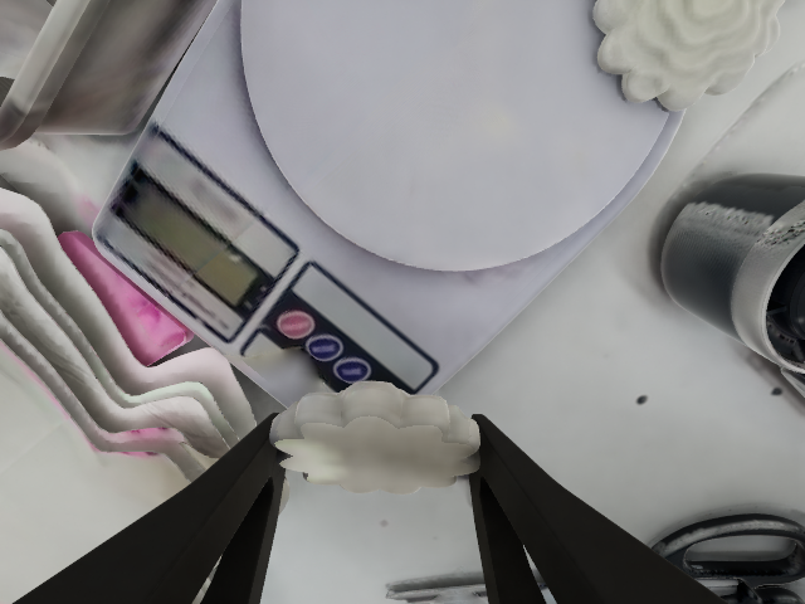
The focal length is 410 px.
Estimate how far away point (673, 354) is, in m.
0.18
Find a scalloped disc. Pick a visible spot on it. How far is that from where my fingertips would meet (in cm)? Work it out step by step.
Where the fingertips would meet: at (378, 431), depth ≈ 10.6 cm
Scalloped disc: at (437, 436), depth ≈ 8.2 cm
Ahead = object depth − fingertip depth = 8.2 − 10.6 = -2.4 cm
Right of the fingertips ≈ 1.3 cm
Down from the fingertips ≈ -0.7 cm
Distance = √(ahead² + right² + down²) = √((-2.4)² + 1.3² + (-0.7)²) = 2.8 cm
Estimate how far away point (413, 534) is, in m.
0.21
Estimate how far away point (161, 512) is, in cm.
6.1
